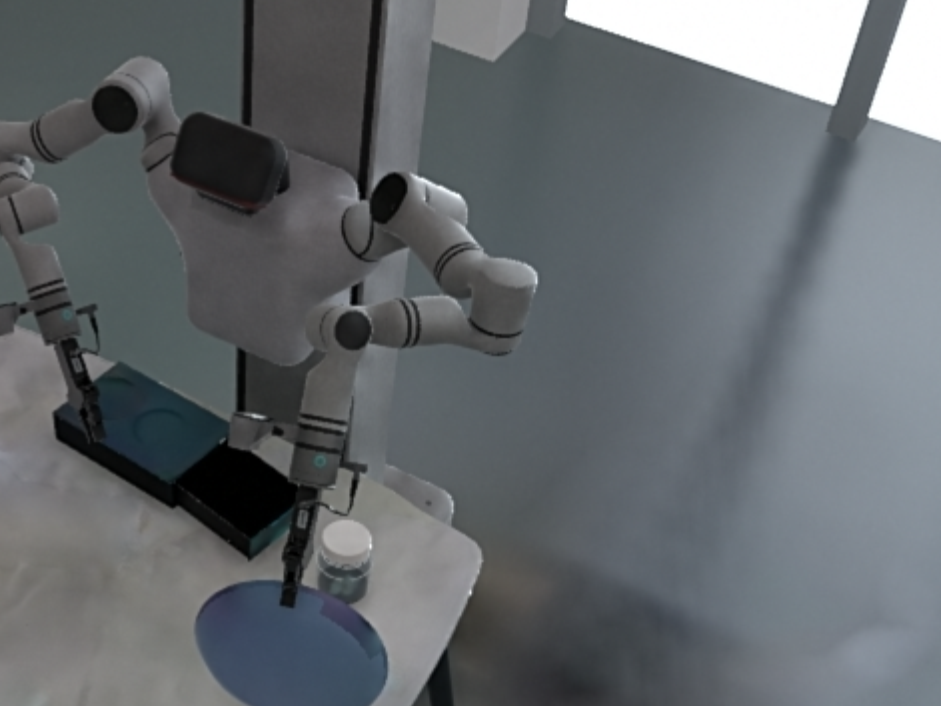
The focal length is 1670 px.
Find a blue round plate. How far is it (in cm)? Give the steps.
Location: (340, 675)
Edge pixels: (202, 607), (378, 695)
Size in the image = √((378 - 202)² + (695 - 607)²) = 197 px
Physical size ≈ 24.3 cm
Depth = focal length · physical size / size in the image = 1670 · 24.3 / 197 = 206.0 cm
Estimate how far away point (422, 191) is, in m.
2.154
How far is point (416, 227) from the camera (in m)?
2.124
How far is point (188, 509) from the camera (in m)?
2.462
